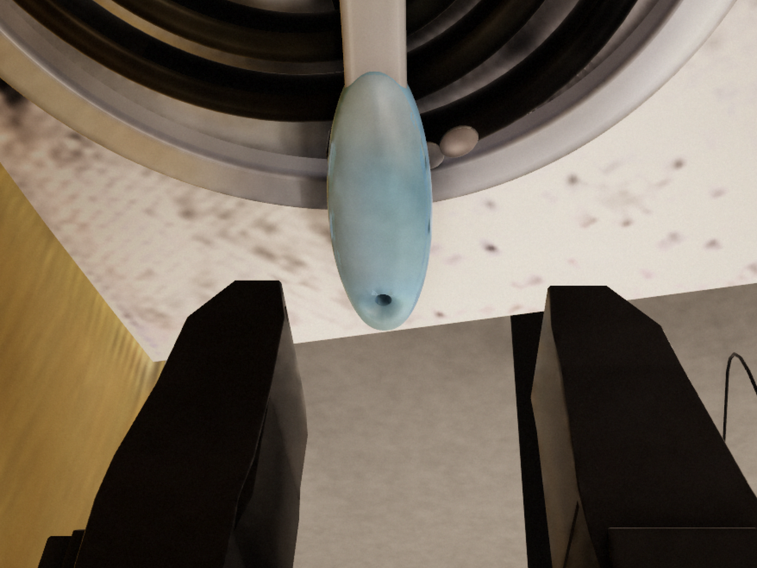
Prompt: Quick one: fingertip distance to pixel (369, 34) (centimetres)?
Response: 4.2 centimetres.

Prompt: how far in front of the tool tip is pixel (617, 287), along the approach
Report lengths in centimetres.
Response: 5.6 centimetres.

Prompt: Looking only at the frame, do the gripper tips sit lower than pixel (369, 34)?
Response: Yes.

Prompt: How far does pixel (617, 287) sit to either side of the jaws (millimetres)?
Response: 42 millimetres right.

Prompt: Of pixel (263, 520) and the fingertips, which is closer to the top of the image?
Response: The fingertips.

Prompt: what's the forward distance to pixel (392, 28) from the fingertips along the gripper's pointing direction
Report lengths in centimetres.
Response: 3.2 centimetres.

